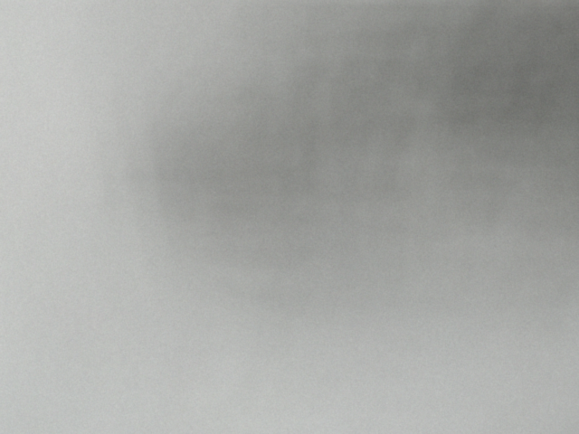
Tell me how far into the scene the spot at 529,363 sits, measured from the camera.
The camera is 16.6 cm from the spot at 529,363.
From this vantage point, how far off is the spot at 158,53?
13.0 cm, roughly.
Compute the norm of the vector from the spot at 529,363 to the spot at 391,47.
Just about 8.7 cm.
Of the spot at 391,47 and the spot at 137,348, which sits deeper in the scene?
The more distant is the spot at 137,348.
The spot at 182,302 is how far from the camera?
Depth: 15.7 cm.
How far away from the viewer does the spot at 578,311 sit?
15.9 cm.
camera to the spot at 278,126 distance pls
Looks like 13.7 cm.
